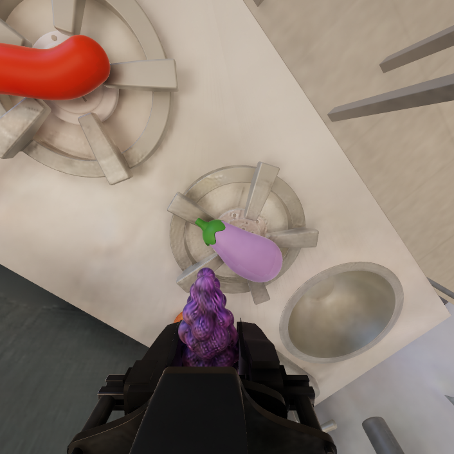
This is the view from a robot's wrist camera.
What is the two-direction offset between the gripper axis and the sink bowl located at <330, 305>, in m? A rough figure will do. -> Right by 0.17 meters / down by 0.09 meters.
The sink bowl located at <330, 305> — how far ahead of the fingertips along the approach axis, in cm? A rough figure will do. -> About 17 centimeters.
